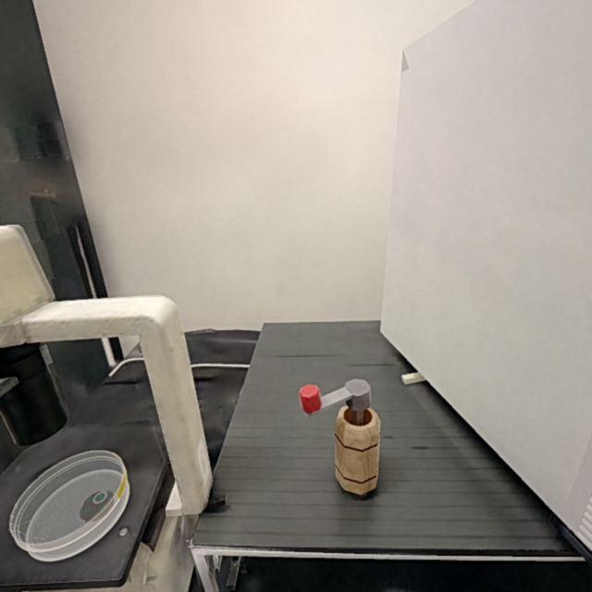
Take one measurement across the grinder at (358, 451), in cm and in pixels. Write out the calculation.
Physical size ≈ 4.6 cm
Edges: (334, 451), (379, 451)
Size in the image = 379 - 334 = 45 px
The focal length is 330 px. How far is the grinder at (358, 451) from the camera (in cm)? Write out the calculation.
Depth = focal length * physical size / size in the image = 330 * 4.6 / 45 = 33.7 cm
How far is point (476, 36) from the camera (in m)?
0.327
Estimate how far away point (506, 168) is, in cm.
30.6
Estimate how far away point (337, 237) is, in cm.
107.4
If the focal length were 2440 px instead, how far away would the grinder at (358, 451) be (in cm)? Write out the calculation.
Depth = focal length * physical size / size in the image = 2440 * 4.6 / 45 = 249.4 cm
